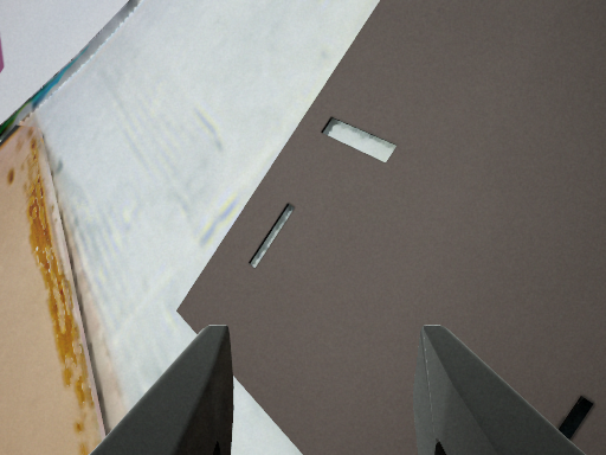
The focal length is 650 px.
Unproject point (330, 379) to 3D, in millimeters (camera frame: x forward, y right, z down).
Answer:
(225, 10, 52)

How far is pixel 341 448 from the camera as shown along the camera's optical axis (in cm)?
21.1

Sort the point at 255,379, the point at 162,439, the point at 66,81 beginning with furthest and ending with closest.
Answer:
the point at 66,81 → the point at 255,379 → the point at 162,439

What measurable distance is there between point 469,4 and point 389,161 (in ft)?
0.232

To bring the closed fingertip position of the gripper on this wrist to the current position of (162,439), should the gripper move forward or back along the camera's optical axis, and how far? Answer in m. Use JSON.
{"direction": "back", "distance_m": 0.034}

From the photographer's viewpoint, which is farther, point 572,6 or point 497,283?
point 572,6

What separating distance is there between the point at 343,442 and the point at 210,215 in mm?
139

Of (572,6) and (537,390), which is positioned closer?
(537,390)

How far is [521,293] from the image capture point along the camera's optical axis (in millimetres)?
194

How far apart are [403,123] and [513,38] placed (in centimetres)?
5.0

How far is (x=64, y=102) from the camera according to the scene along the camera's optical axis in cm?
48.5

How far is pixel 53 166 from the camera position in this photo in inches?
17.63

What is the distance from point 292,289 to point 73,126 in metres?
0.273

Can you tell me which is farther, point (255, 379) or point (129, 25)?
point (129, 25)

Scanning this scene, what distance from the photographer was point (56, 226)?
39.5 cm

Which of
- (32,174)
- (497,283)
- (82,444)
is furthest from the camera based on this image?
(32,174)

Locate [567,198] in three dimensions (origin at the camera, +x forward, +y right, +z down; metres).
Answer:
(0.197, 0.080, -0.009)

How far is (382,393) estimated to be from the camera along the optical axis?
0.687 feet

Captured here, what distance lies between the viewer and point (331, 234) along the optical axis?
9.93 inches

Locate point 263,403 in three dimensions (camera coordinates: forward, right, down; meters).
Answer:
(0.239, -0.015, 0.065)

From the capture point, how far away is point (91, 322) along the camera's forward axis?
1.113ft

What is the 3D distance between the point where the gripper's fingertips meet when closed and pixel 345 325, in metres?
0.142

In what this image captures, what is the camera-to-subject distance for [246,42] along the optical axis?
0.358m

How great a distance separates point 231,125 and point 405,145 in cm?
11.7

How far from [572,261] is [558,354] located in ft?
0.091

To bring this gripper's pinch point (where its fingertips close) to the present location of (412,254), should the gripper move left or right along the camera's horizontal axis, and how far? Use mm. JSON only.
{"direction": "right", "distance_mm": 35}

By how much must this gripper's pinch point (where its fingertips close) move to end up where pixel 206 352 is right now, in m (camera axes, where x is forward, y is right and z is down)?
(-0.015, -0.014, -0.004)
